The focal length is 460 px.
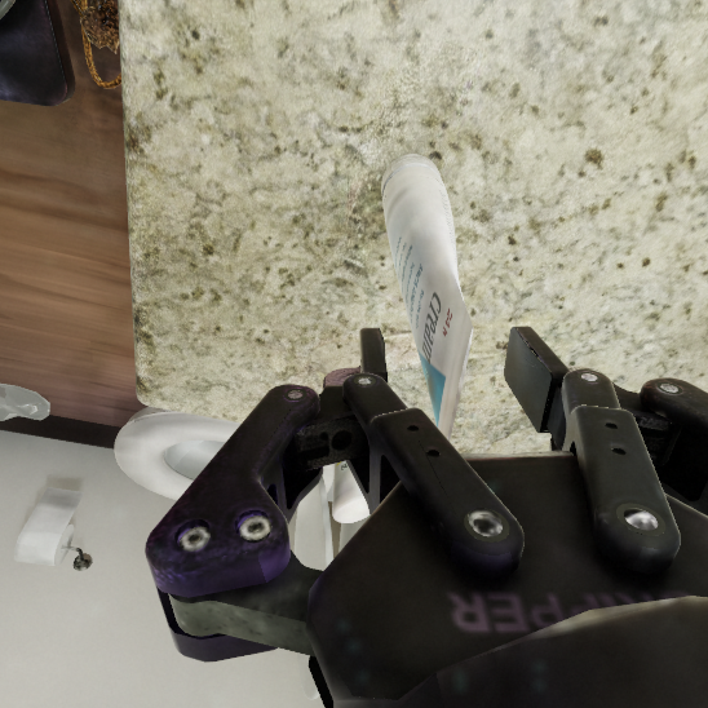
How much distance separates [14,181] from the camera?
1149mm

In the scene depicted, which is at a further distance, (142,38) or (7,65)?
(7,65)

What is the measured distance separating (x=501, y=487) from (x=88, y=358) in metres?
1.673

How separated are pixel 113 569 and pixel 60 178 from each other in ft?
3.538

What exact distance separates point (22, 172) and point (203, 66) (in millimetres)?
1168

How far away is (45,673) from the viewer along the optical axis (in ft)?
3.732

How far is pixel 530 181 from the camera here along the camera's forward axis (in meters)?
0.294

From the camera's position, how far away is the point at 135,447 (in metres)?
1.127

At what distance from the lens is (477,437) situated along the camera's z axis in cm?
45.0

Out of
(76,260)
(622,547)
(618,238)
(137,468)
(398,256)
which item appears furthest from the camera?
(76,260)

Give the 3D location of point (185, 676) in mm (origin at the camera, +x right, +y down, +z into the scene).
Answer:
(-443, 849, 1206)

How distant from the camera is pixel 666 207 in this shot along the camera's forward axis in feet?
0.993

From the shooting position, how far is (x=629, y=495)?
79mm

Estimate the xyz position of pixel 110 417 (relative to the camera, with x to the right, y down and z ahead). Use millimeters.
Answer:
(-884, 233, 1687)

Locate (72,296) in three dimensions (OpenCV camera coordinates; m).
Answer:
(-0.816, -0.166, 1.358)

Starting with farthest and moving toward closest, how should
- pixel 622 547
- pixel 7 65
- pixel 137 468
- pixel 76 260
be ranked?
pixel 76 260 → pixel 137 468 → pixel 7 65 → pixel 622 547

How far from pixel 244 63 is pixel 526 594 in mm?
283

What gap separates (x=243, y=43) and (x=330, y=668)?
0.285 meters

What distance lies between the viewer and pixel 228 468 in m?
0.093

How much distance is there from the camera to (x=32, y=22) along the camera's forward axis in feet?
1.121

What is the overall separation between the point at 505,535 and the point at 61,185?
54.49 inches

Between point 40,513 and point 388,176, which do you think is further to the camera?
point 40,513
